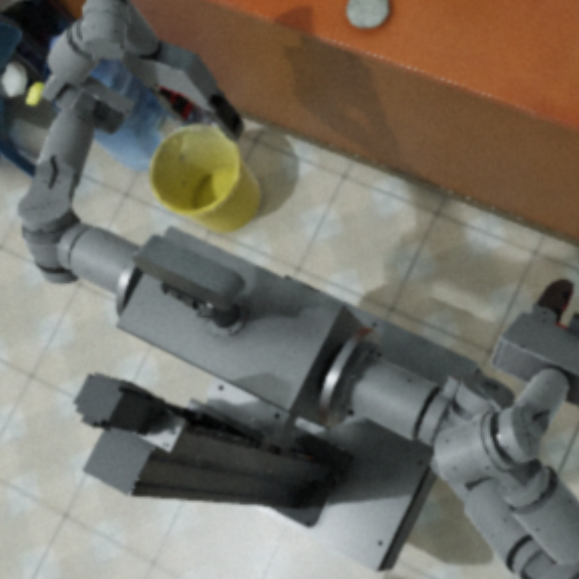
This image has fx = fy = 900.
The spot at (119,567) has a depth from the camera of 2.54 metres.
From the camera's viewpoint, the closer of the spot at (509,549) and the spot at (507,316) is the spot at (509,549).
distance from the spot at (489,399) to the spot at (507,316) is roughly 1.16 metres
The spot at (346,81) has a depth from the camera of 2.08 metres.
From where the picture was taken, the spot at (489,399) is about 1.27 metres away.
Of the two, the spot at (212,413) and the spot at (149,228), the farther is the spot at (149,228).
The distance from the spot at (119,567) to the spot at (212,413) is 1.17 metres.
